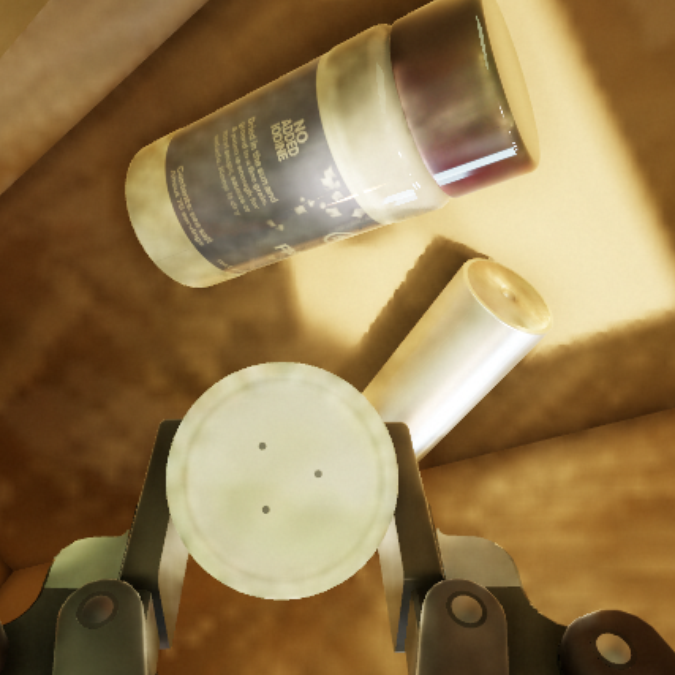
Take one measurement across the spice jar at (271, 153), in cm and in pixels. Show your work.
Real span ≈ 4.2 cm
Edges: (250, 93), (305, 252)
Span in pixels = √((305 − 250)² + (252 − 93)²) = 168 px
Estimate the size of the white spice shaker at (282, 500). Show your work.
Real span ≈ 3.8 cm
Edges: (282, 362), (282, 598)
Span in pixels = 598 − 362 = 236 px
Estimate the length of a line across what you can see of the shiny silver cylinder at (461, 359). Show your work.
Real span ≈ 3.0 cm
Edges: (420, 318), (491, 389)
Span in pixels = √((491 − 420)² + (389 − 318)²) = 100 px
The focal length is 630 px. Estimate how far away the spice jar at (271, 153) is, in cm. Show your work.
Depth = focal length × real span / span in pixels = 630 × 4.2 / 168 = 15.8 cm
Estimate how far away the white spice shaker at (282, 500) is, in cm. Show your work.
Depth = focal length × real span / span in pixels = 630 × 3.8 / 236 = 10.1 cm
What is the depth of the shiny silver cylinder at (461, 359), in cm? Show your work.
Depth = focal length × real span / span in pixels = 630 × 3.0 / 100 = 18.9 cm
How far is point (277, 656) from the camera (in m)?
0.217
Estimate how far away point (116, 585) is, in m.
0.092
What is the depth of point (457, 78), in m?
0.127
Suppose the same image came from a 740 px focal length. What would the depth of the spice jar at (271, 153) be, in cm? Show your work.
Depth = focal length × real span / span in pixels = 740 × 4.2 / 168 = 18.5 cm
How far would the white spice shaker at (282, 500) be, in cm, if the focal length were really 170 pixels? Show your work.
Depth = focal length × real span / span in pixels = 170 × 3.8 / 236 = 2.7 cm
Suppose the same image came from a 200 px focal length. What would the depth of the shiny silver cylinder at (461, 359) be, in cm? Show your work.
Depth = focal length × real span / span in pixels = 200 × 3.0 / 100 = 6.0 cm
